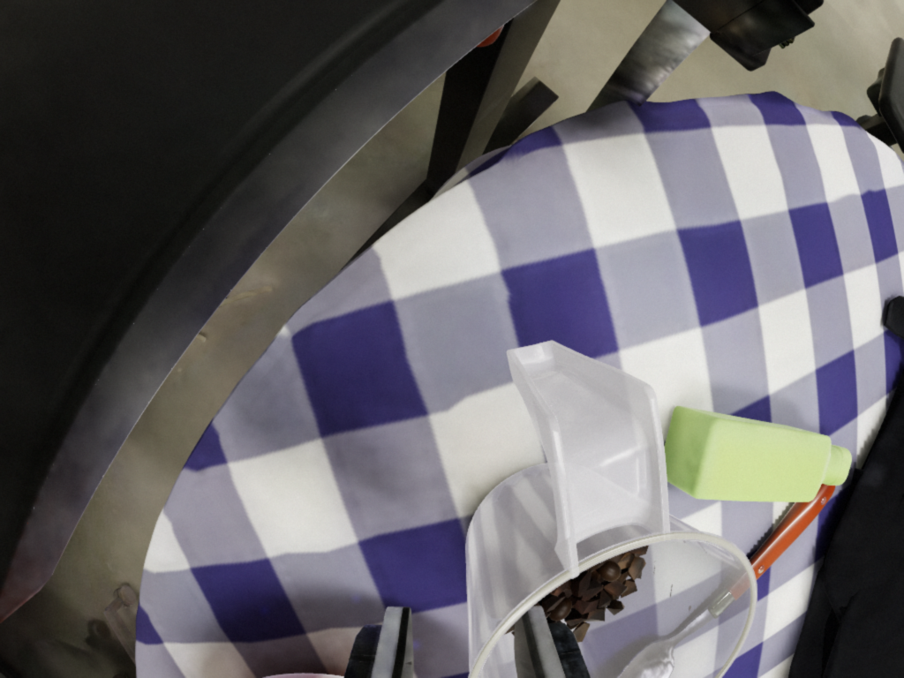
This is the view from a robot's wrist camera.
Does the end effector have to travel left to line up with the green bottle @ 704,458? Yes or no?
No
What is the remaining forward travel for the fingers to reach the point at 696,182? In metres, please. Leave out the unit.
0.073
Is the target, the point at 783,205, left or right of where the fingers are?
right
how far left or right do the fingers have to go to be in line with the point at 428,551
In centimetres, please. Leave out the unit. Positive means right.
-1.3
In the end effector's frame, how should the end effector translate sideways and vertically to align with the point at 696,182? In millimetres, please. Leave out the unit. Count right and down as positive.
(106, -149)
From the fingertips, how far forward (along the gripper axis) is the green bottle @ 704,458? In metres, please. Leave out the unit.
0.040
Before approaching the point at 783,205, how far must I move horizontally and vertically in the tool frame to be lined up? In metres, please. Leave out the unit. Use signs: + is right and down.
(0.165, -0.146)
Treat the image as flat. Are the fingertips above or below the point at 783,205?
Below
